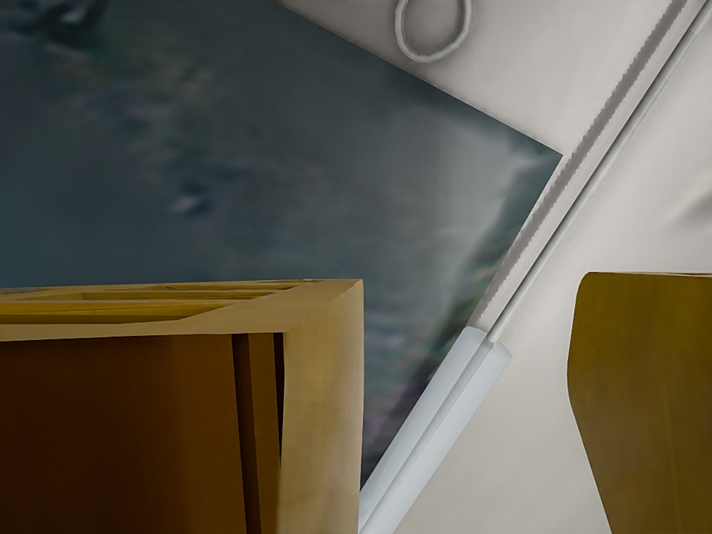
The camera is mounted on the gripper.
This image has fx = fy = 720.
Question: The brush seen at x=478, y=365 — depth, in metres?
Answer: 0.127m

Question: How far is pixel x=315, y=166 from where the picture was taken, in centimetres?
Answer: 12.2cm

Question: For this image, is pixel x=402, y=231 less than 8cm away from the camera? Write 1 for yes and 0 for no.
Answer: 0

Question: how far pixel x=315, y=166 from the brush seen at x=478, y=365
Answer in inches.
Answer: 1.8in

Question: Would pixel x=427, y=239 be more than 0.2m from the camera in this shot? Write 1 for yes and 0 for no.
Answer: 0

